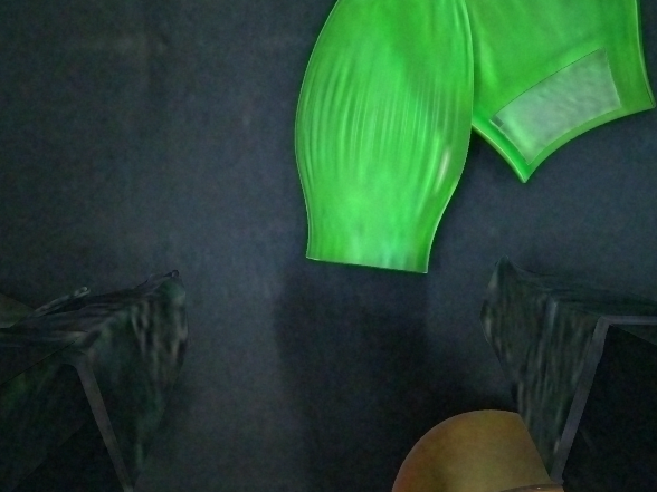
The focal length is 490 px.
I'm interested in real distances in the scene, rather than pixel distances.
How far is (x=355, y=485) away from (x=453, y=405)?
3.0cm

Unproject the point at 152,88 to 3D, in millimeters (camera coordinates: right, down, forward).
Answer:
(-37, -33, 102)

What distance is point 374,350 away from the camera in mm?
109

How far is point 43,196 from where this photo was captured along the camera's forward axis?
108 millimetres

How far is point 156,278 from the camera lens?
0.241 ft

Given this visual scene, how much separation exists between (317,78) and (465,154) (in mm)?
31

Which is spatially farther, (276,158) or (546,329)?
(276,158)

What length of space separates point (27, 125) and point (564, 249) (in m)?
0.118

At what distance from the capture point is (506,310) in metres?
0.072

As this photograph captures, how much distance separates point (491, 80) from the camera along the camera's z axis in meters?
0.094

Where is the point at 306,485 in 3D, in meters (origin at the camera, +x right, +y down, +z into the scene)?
(-0.005, 0.057, 0.117)

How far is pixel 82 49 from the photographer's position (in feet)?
0.333

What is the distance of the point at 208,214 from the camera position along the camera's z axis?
106 mm

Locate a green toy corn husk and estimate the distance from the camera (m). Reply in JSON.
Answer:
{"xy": [410, 161], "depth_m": 0.089}

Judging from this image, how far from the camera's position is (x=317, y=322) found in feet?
0.357

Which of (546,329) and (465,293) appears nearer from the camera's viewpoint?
(546,329)

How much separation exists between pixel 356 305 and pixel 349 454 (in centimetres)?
3.6

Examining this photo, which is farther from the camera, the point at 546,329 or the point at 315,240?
the point at 315,240
